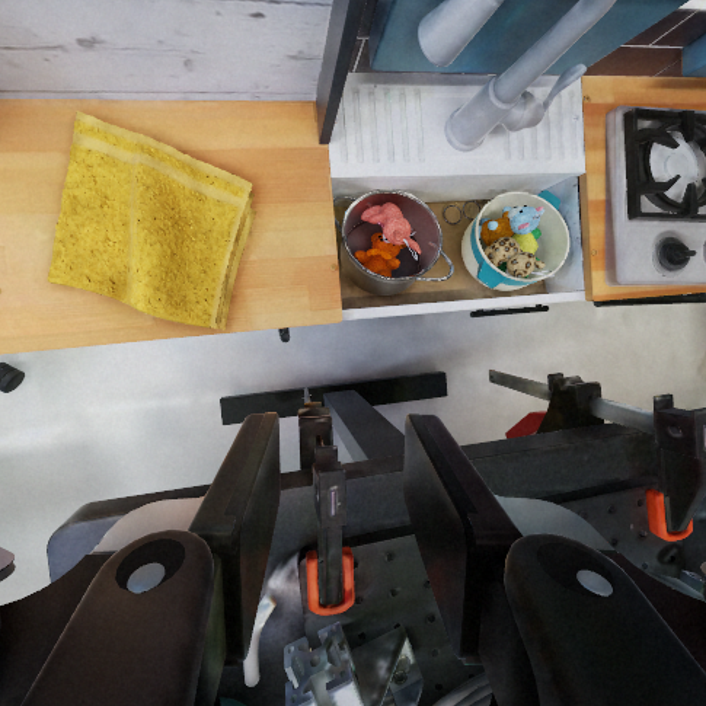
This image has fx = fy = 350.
Input: To point the jaws dead-on at the yellow towel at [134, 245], how much should they move horizontally and vertically in the gripper frame?
A: 0.186 m left; 0.062 m down
B: 0.186 m right; 0.062 m down
C: 0.186 m left; 0.062 m up
D: 0.186 m right; 0.062 m up
Output: C
Input: right of the claw: the pink plushie at [390, 223]?
A: Yes
B: No
Output: A
Input: How far forward, along the gripper's axis, is the pink plushie at [390, 223] from the tips of the jaws?
A: 0.376 m
B: 0.251 m
C: 0.167 m
Output: A
Input: what's the forward distance to the yellow towel from the fingertips along the gripper's axis
A: 0.154 m
B: 0.268 m
Output: B
Input: Along the approach direction, how far is the spot at pixel [339, 48] past the fingertips?
A: 0.050 m
B: 0.220 m
C: 0.105 m
D: 0.024 m
Output: B
Input: depth from camera for the spot at pixel [70, 192]
A: 0.182 m
B: 0.096 m
C: 0.348 m
D: 0.663 m
Output: C
Input: Using the camera on the wrist, should the hand be nudged up or down to point right at the pink plushie at [390, 223]?
A: up
B: down
Output: A
Input: Before approaching the spot at pixel [70, 192], how far must I move horizontally and vertically to be lined up?
A: 0.255 m right; 0.113 m up
B: 0.255 m left; 0.113 m up
C: 0.255 m right; 0.113 m down
D: 0.255 m left; 0.113 m down
Output: B
